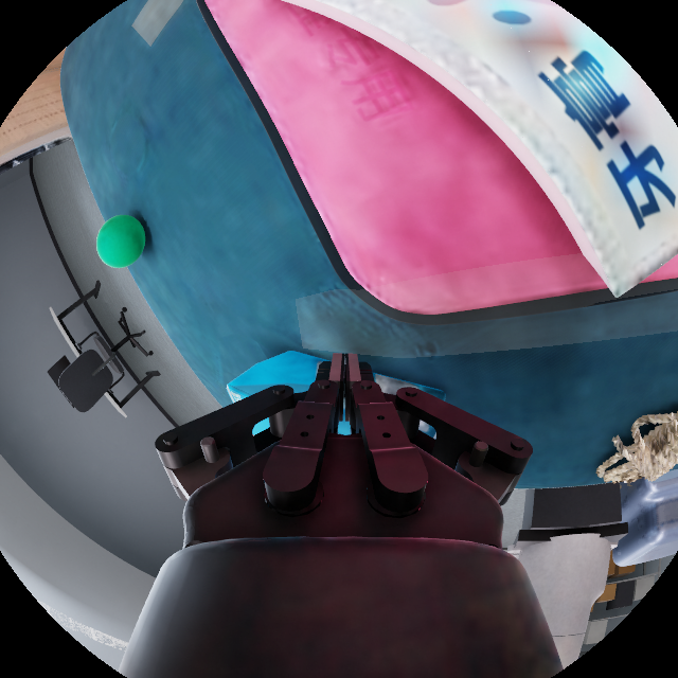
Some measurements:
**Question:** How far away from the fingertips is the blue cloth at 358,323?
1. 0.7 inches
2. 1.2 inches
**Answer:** 2

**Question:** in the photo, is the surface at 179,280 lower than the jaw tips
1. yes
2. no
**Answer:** 2

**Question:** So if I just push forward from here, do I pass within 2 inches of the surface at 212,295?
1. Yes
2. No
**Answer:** 2

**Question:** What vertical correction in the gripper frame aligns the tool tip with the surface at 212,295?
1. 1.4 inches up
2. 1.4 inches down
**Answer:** 1

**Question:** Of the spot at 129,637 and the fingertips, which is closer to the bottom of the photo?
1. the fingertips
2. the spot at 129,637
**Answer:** 2

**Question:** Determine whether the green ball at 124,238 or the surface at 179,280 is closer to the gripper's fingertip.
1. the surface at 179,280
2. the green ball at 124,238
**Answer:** 1

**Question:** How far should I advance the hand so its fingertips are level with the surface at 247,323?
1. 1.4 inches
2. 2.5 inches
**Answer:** 2

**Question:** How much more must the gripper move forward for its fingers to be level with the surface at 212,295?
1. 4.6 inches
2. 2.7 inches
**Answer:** 2

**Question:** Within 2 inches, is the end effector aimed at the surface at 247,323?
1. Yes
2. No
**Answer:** 2

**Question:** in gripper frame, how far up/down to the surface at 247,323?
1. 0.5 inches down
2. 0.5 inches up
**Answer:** 2

